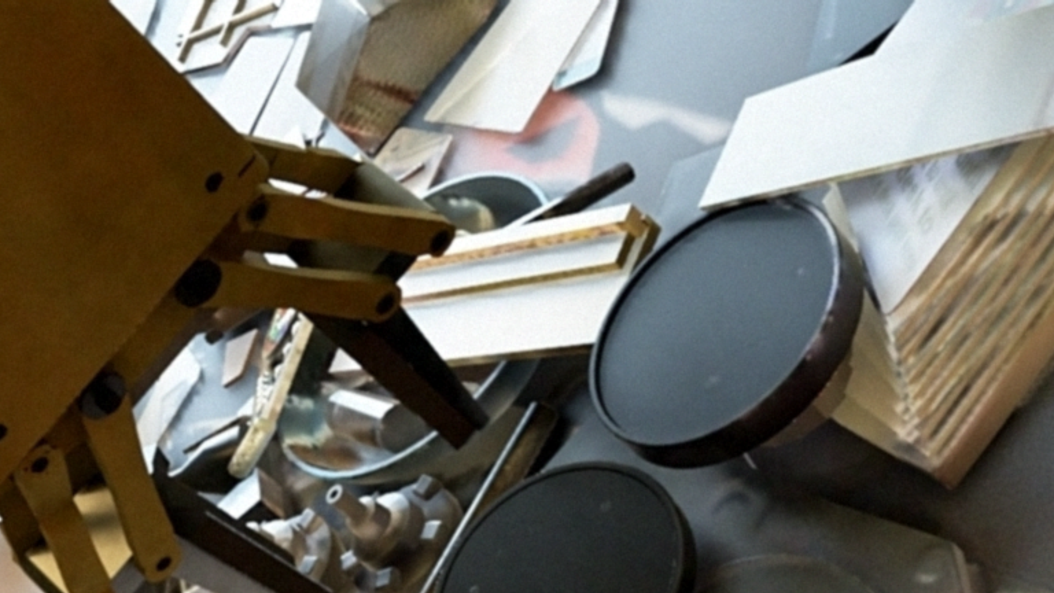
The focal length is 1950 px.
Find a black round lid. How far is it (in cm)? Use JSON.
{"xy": [714, 365], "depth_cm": 48.6}
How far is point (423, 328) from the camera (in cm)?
59.9
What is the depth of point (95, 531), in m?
0.434
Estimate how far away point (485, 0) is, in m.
0.721
